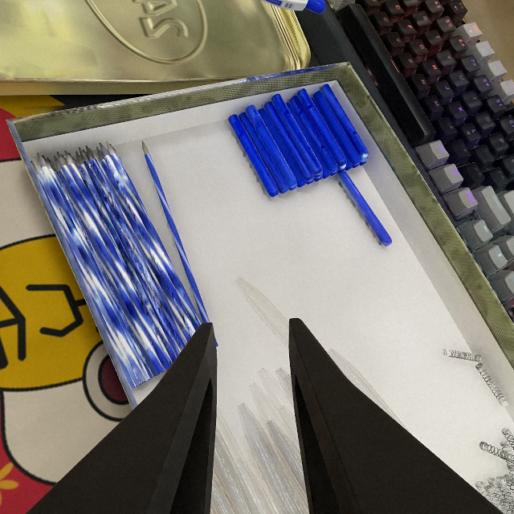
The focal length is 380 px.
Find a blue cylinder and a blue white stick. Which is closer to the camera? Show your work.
Blue cylinder: at (332, 142), depth: about 23.9 cm
Blue white stick: at (99, 222), depth: about 18.1 cm
Compare the depths: 18.1 < 23.9
Answer: blue white stick
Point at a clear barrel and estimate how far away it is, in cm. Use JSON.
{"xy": [281, 499], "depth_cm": 15.3}
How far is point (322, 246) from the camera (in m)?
0.233
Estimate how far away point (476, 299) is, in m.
0.235
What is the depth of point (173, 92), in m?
0.191
